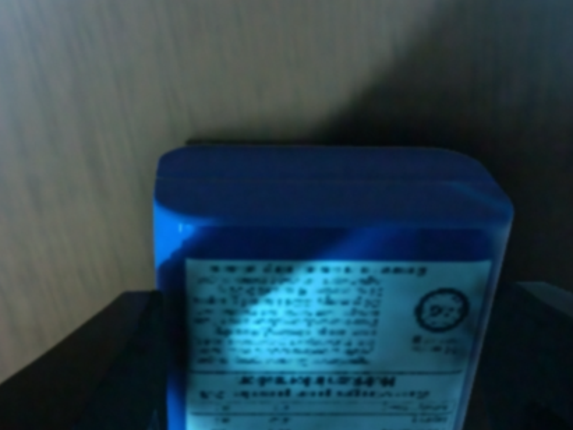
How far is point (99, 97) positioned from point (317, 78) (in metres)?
0.027

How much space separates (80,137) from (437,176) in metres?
0.044

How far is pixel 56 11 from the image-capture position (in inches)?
3.33

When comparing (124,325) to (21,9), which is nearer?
(124,325)

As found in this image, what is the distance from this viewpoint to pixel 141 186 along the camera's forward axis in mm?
96

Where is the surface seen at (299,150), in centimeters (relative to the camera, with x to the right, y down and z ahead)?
(0.2, -0.8, 9.2)

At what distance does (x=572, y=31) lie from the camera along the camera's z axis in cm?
9.2

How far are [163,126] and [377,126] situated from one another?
0.089 ft

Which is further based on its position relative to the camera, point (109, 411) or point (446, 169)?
point (446, 169)

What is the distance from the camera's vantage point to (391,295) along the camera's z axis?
8.1 cm

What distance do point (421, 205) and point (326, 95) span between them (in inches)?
0.81

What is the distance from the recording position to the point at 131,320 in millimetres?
65

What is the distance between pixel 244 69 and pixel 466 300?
3.8cm

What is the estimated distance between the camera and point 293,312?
0.266ft

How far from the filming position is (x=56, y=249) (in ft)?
0.326

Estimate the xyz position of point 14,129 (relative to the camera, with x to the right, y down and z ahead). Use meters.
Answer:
(-0.034, -0.011, 0.091)

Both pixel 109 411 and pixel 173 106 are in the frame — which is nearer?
pixel 109 411

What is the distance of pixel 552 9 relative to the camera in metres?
0.090

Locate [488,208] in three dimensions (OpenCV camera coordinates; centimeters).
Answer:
(2.2, -0.1, 8.1)

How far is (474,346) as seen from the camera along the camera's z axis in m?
0.087
